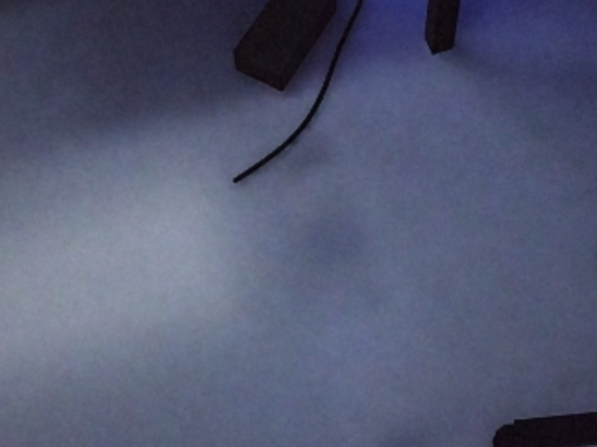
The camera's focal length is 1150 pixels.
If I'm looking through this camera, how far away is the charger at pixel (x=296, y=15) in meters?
1.91 m.
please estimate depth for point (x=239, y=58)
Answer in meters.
1.89 m.
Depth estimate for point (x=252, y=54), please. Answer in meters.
1.88 m.
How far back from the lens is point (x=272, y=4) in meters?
1.92 m.
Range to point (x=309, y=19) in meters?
1.90 m.
